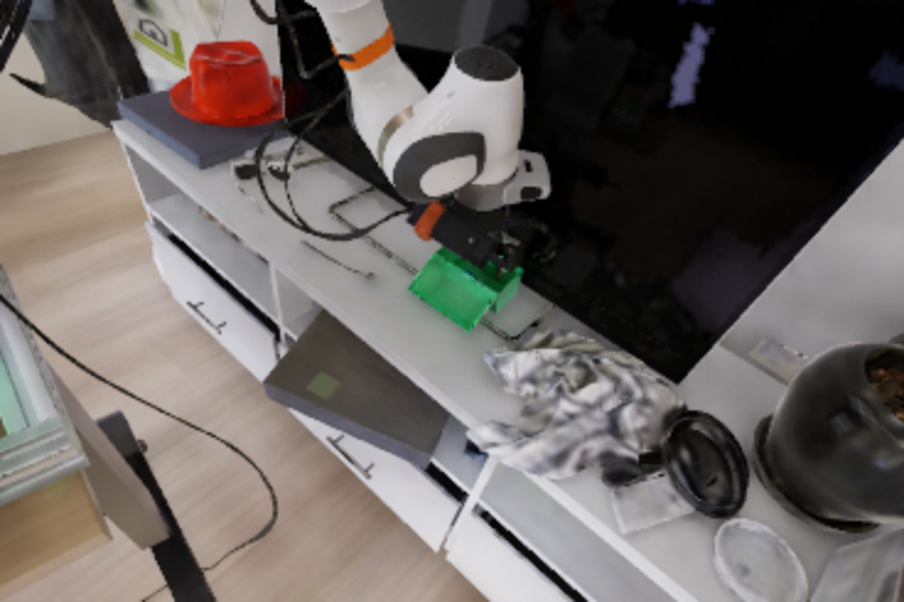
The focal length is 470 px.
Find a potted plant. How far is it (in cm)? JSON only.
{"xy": [897, 448], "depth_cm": 51.7}
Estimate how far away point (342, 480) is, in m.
1.212
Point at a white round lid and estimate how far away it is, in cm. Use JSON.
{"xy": [752, 559], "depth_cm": 61.3}
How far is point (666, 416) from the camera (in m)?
0.668
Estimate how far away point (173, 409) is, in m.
1.256
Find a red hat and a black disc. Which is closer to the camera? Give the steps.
Red hat: pixel (232, 89), depth ≈ 97.7 cm
Black disc: pixel (701, 455), depth ≈ 66.2 cm
Compare the depths: 66.2 < 97.7
Answer: black disc
